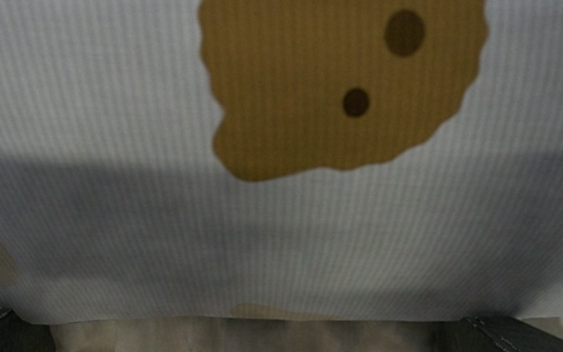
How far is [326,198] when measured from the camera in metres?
0.07

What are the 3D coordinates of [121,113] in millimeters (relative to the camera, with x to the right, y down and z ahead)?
(-19, -7, 60)

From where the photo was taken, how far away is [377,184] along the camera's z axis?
0.07 m

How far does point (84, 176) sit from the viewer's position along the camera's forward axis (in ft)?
0.22

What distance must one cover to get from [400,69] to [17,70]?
4.4 cm

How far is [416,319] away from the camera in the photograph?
0.11 m

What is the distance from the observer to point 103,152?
6.4 centimetres

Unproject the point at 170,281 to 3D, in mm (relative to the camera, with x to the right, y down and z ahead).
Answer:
(-19, 18, 88)

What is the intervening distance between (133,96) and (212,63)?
1.0 centimetres

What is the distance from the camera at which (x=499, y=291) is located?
3.73 inches

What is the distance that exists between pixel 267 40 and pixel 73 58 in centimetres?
2.2

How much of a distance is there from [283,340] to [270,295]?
0.03 metres

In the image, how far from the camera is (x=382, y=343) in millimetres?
135

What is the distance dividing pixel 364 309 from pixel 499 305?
0.03m

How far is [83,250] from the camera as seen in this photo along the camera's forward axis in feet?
0.27

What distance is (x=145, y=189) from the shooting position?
0.07 metres

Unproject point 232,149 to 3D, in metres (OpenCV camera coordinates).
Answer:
(-0.006, -0.003, 0.062)
